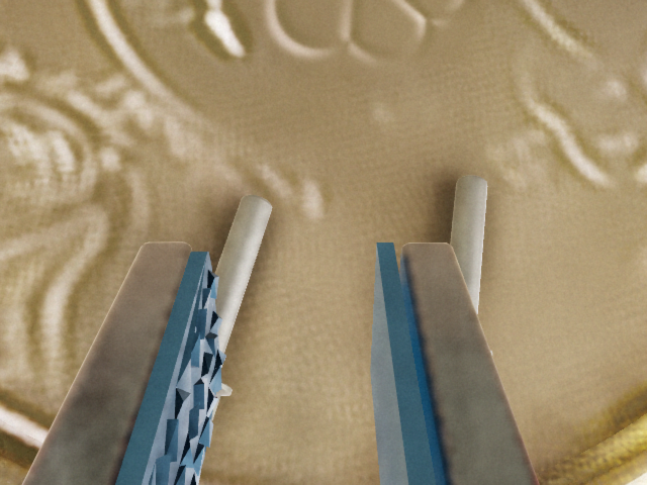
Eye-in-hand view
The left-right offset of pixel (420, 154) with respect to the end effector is 2.3 cm to the right.
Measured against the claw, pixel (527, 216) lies right.
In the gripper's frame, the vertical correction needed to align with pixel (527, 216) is 1.5 cm down.
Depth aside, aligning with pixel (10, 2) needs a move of 5.8 cm to the left and 2.3 cm up.
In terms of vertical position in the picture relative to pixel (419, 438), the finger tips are further up.
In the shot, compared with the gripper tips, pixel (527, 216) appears higher.
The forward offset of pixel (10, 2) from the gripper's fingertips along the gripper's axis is 6.8 cm.
